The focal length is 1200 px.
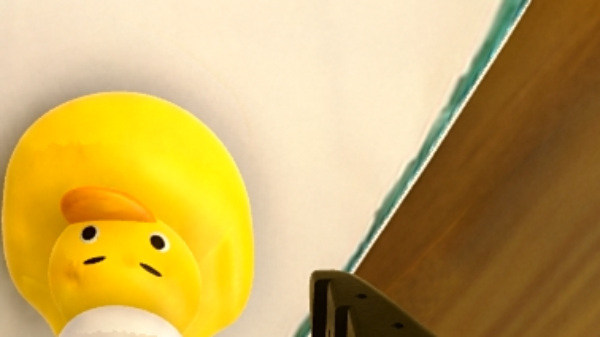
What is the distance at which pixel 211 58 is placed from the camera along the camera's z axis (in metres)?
0.239

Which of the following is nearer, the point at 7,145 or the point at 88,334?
the point at 88,334

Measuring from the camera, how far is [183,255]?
0.208 m

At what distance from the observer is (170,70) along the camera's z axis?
240 millimetres

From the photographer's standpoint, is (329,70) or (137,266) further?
(329,70)

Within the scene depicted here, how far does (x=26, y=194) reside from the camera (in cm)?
22.6

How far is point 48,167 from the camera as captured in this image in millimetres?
222

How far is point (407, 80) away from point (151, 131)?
0.184 ft

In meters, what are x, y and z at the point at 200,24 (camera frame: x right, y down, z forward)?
(-0.020, -0.028, 0.236)

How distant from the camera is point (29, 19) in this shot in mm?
232

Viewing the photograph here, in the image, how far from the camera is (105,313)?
19.4cm

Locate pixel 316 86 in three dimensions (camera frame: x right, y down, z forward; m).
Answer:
(0.003, -0.017, 0.244)

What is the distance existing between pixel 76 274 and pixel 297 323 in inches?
3.10

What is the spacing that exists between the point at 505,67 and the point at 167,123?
0.073 meters

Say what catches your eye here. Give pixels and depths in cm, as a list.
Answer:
- yellow duck toy (130,269): 20.0 cm

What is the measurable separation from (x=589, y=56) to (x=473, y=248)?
0.049 m

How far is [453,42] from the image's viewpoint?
243 mm

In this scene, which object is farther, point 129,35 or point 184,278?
point 129,35
